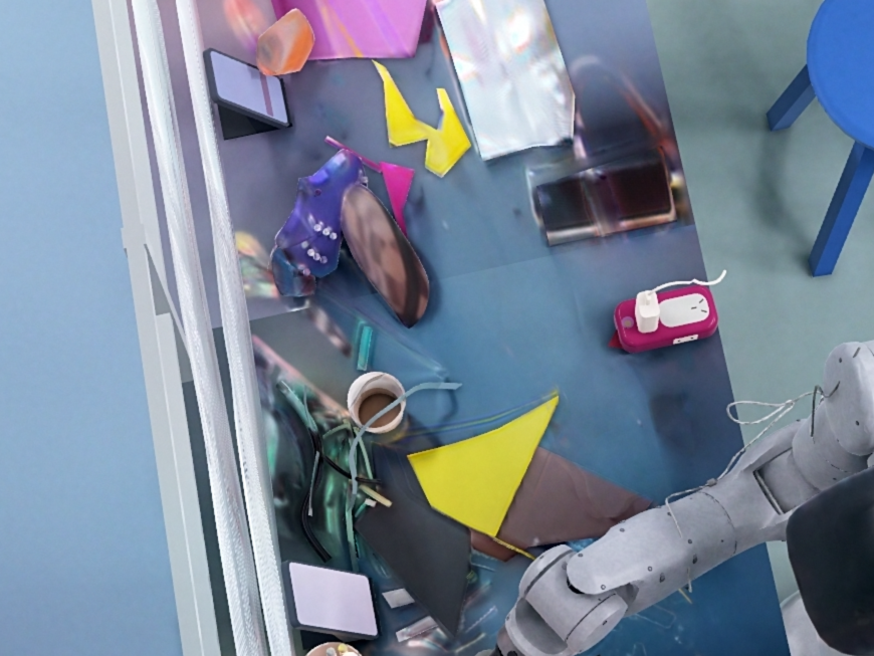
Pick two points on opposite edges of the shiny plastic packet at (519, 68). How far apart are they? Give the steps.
Real span: about 13.4 cm
Endpoints: (461, 86), (561, 56)
Apparent span = sqrt((561 - 461)^2 + (86 - 56)^2) = 104 px
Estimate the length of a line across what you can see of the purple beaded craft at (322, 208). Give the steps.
Real span: about 16.5 cm
Endpoints: (299, 269), (345, 149)
Apparent span = sqrt((345 - 299)^2 + (269 - 149)^2) = 129 px
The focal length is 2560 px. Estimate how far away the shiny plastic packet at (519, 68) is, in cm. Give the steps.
Depth = focal length * real span / apparent span = 2560 * 13.4 / 104 = 329.8 cm
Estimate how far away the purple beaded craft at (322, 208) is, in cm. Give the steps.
Depth = focal length * real span / apparent span = 2560 * 16.5 / 129 = 327.4 cm
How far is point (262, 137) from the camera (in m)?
3.28
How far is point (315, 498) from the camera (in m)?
3.12
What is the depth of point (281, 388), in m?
3.16
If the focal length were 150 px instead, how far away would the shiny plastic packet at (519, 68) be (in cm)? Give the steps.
Depth = focal length * real span / apparent span = 150 * 13.4 / 104 = 19.3 cm
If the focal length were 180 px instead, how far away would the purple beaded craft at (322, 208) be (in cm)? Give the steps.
Depth = focal length * real span / apparent span = 180 * 16.5 / 129 = 23.0 cm
